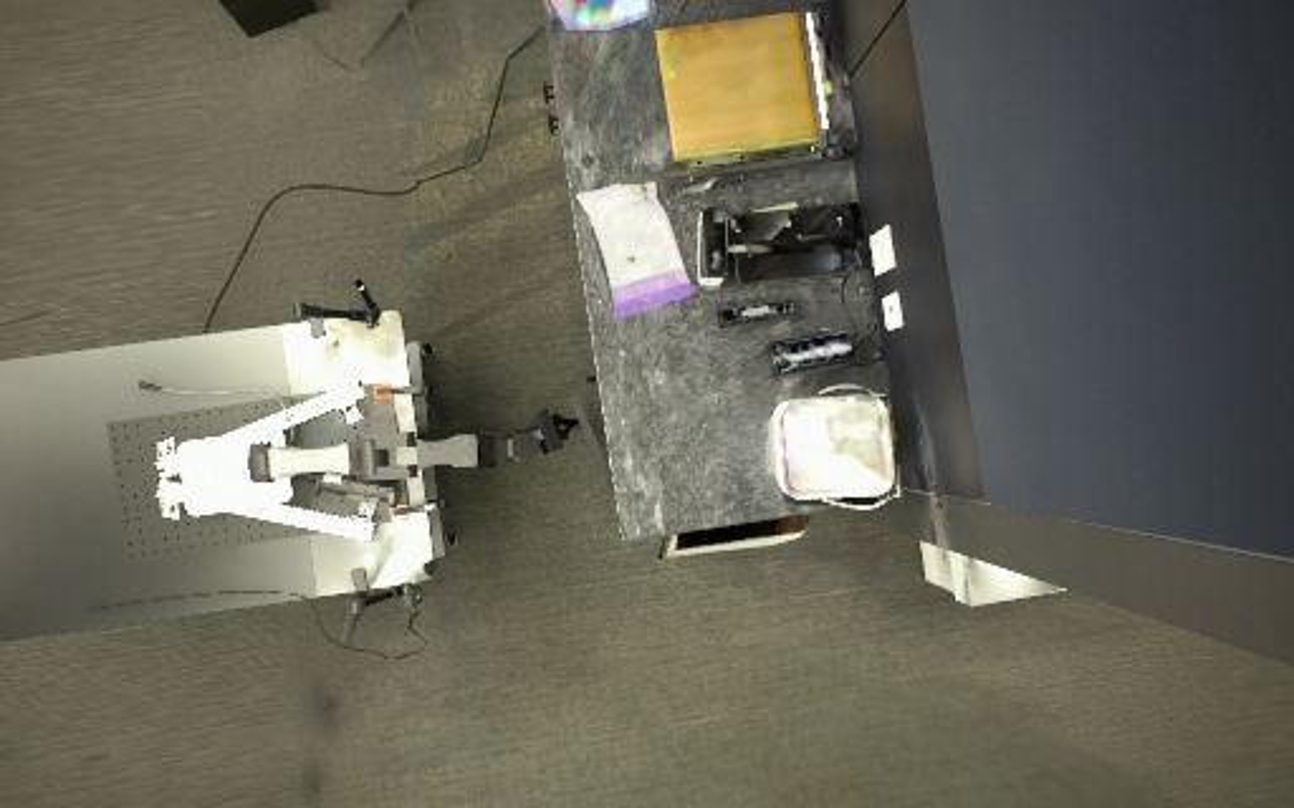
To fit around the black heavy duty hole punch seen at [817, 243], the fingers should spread 0.16m.
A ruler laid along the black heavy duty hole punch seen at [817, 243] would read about 0.28m.
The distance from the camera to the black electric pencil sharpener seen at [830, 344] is 2.31m.
